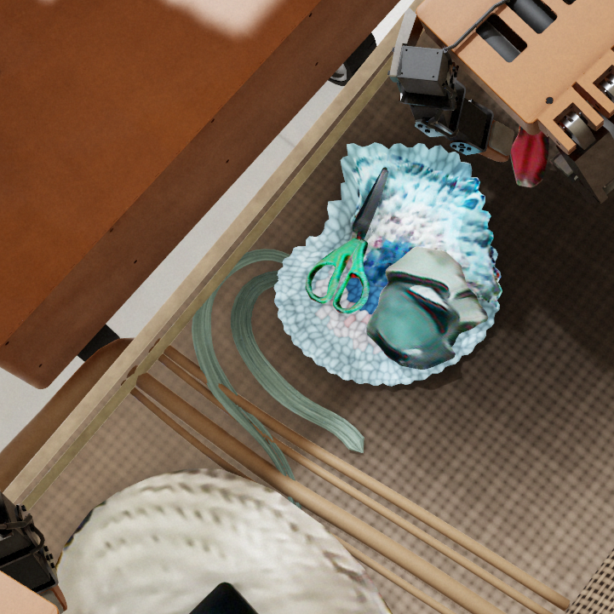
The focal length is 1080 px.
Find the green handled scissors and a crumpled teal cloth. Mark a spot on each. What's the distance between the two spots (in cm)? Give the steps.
Green handled scissors: at (375, 196), depth ≈ 94.6 cm
Crumpled teal cloth: at (430, 304), depth ≈ 91.1 cm
Offset in the image plane ≈ 10.5 cm
Depth offset = 94.6 - 91.1 = 3.5 cm
Total distance = sqrt(offset in the image plane^2 + depth offset^2) = sqrt(10.5^2 + 3.5^2) = 11.1 cm
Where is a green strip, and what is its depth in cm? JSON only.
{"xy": [201, 324], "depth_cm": 94.2}
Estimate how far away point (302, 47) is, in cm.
101.3
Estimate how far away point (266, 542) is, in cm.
87.9
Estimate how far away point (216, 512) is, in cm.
89.0
